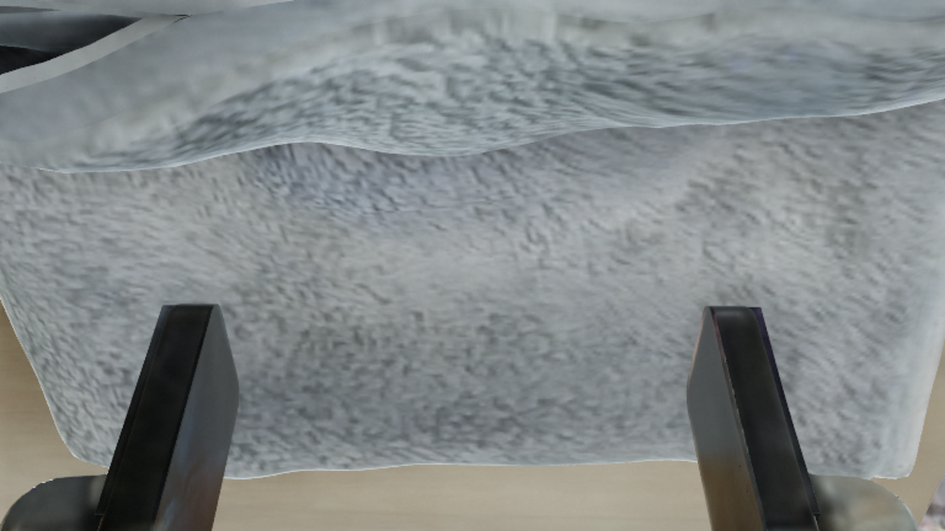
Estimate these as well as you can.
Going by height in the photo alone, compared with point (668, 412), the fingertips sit higher.
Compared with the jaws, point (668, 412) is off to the right.
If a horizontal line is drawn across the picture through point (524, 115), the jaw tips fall below it.
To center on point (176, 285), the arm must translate left.
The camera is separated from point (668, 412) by 18.1 centimetres.
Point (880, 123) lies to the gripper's right.
